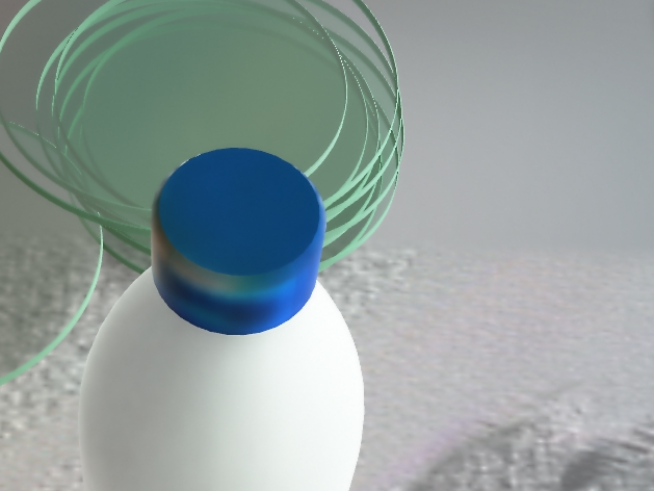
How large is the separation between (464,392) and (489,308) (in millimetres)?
39

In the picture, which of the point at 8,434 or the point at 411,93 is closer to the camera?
the point at 8,434

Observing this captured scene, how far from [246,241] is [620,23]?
1.299ft

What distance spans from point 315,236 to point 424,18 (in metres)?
0.354

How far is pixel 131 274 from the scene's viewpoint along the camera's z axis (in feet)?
1.554

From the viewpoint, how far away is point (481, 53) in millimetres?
562

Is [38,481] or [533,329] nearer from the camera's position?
[38,481]

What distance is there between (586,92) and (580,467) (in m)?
0.184

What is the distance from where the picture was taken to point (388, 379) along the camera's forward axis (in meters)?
0.459

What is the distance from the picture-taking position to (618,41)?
57.6cm

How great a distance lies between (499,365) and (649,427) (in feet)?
0.192

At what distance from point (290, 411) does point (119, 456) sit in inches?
1.58

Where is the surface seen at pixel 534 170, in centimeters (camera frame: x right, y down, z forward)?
(8.7, -3.1, 52.6)

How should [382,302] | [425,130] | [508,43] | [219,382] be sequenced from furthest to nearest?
[508,43] > [425,130] > [382,302] > [219,382]

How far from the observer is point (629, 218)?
1.692 ft

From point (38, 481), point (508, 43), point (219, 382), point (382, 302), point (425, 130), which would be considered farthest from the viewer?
point (508, 43)

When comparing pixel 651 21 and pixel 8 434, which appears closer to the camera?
pixel 8 434

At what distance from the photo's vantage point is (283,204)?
0.237m

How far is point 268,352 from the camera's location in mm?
250

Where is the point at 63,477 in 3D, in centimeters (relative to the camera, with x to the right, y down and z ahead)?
(-8.8, 7.8, 42.3)

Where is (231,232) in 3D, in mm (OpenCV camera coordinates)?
(-18, -2, 232)

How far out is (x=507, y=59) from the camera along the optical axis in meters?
0.561

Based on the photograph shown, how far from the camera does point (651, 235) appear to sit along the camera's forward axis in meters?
0.512
